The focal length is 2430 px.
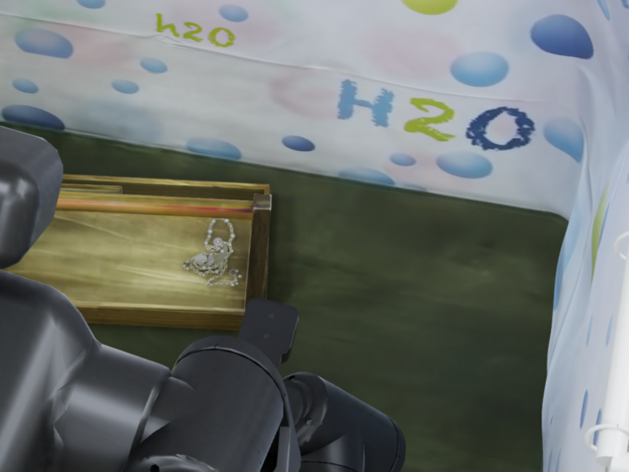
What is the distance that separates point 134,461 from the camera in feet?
5.385

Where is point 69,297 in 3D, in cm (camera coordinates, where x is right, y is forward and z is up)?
(-25.1, 248.5, -6.3)

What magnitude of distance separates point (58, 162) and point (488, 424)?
0.885 m

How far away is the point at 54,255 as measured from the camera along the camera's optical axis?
98.63 inches

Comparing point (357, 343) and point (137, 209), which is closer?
point (137, 209)

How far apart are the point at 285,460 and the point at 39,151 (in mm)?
289

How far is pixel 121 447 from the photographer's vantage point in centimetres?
165.5

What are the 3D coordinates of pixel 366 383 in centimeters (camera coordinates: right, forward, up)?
(5.3, 246.4, -14.9)

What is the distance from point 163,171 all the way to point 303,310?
0.217m

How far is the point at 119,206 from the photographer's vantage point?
226.5 centimetres

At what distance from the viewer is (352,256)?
8.294 ft

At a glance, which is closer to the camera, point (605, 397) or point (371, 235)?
point (605, 397)

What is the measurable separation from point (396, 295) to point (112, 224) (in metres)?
0.304

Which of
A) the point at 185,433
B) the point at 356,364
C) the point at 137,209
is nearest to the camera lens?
the point at 185,433

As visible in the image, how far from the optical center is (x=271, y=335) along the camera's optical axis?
2.161 meters

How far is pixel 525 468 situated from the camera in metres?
2.431

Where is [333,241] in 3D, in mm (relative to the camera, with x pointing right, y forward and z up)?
(20, 2535, -5)

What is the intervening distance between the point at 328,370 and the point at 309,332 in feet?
0.154

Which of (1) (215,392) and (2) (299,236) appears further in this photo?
(2) (299,236)

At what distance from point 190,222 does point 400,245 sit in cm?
22.1

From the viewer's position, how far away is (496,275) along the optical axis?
252.7 cm

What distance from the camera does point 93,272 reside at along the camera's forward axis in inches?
98.39

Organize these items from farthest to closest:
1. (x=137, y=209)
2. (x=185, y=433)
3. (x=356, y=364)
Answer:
1. (x=356, y=364)
2. (x=137, y=209)
3. (x=185, y=433)
